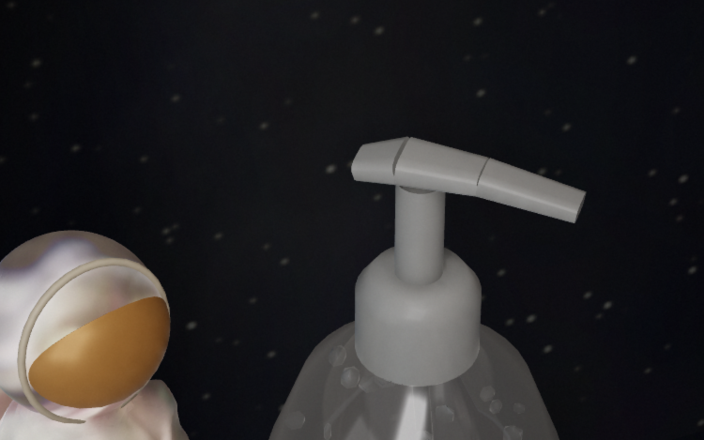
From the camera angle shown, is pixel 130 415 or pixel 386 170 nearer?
pixel 130 415

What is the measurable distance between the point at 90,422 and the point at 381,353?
186mm

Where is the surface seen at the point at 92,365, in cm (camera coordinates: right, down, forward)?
(-4.6, 2.6, 51.2)

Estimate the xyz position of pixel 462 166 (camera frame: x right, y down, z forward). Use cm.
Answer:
(2.6, -1.3, 67.9)

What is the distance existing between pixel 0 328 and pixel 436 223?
0.638ft

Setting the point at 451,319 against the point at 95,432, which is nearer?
the point at 95,432

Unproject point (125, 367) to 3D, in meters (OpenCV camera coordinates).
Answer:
(-0.040, 0.026, 0.515)

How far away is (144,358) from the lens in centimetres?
51.8

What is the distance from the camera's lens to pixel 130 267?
0.52 metres

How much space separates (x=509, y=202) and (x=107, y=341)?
18.5 centimetres

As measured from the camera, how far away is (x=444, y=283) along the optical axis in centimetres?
70.2

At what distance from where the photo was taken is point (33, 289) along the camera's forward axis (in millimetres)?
514

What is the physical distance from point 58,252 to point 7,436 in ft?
0.13

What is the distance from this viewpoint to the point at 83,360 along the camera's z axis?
512 millimetres

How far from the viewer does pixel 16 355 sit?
1.688 feet

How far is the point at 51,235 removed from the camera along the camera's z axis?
0.52 metres

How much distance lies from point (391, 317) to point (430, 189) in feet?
0.12

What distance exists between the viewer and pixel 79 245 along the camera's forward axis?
52.0 cm

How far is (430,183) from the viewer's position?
2.229ft

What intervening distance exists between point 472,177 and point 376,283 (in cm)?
4.2

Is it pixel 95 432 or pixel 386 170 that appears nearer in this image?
pixel 95 432
